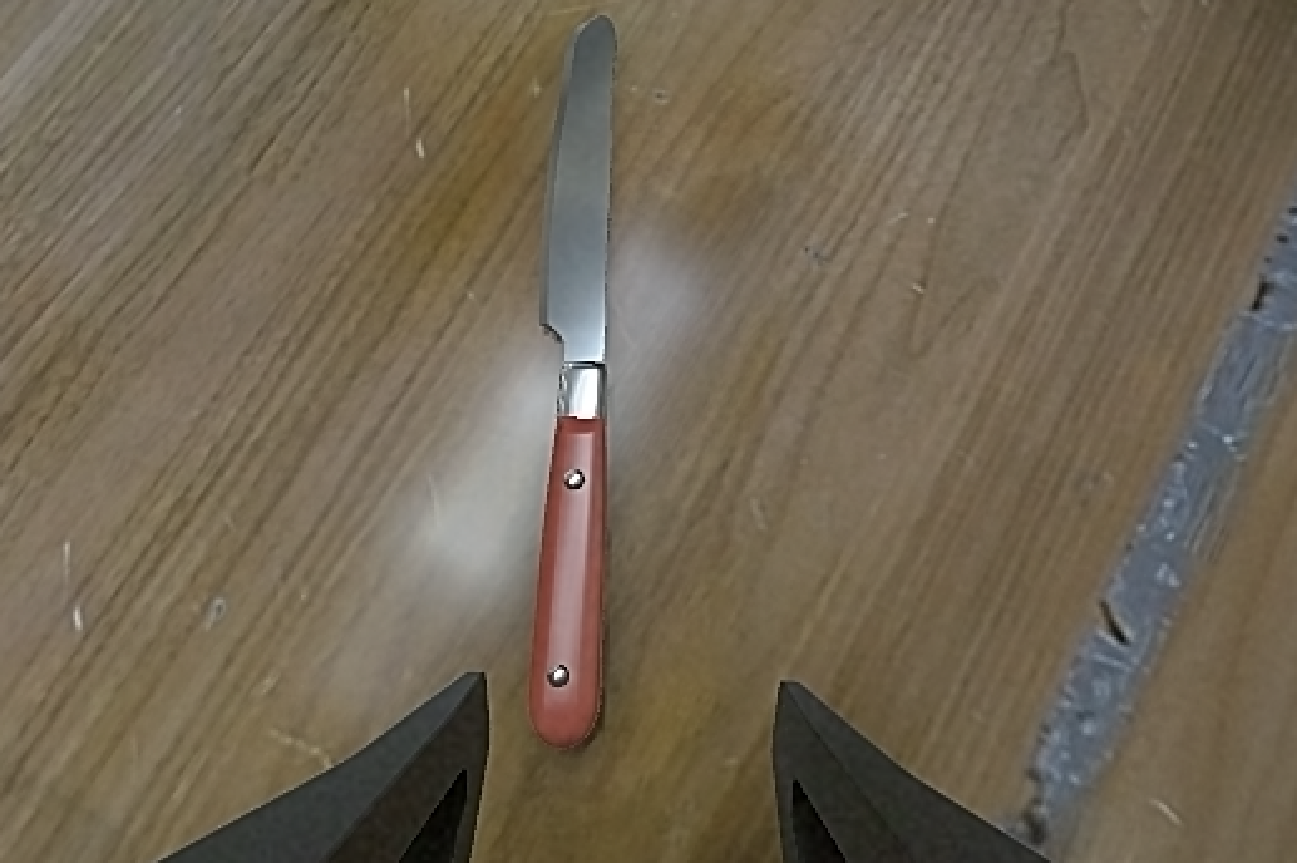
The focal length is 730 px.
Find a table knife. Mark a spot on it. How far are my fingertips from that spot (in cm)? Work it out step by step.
Where the fingertips would meet: pixel (631, 711), depth ≈ 11.5 cm
Table knife: pixel (555, 640), depth ≈ 18.4 cm
Ahead = object depth - fingertip depth = 18.4 - 11.5 = 6.9 cm
Right of the fingertips ≈ -2.1 cm
Down from the fingertips ≈ 0.3 cm
Straight-line distance = sqrt(ahead^2 + right^2 + down^2) = sqrt(6.9^2 + (-2.1)^2 + 0.3^2) = 7.2 cm
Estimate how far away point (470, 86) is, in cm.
22.1
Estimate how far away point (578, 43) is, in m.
0.222
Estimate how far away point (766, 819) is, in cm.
19.1
